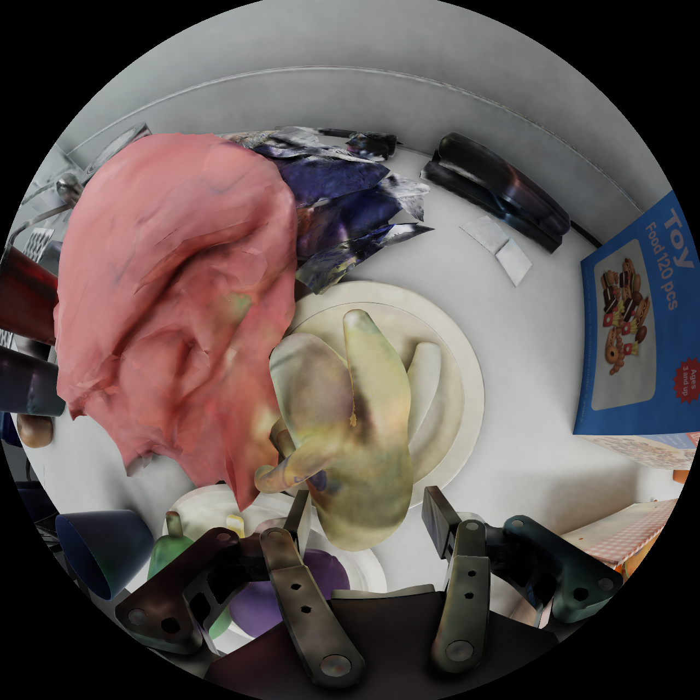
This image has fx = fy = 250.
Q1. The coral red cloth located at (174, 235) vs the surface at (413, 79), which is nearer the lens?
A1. The coral red cloth located at (174, 235) is closest.

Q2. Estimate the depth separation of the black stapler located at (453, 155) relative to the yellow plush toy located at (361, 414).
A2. About 0.076 meters further away.

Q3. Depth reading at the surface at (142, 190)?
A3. That's 0.095 meters.

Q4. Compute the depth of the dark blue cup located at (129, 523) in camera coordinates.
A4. I'd say 0.115 meters.

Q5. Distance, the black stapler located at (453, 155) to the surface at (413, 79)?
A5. roughly 0.093 meters

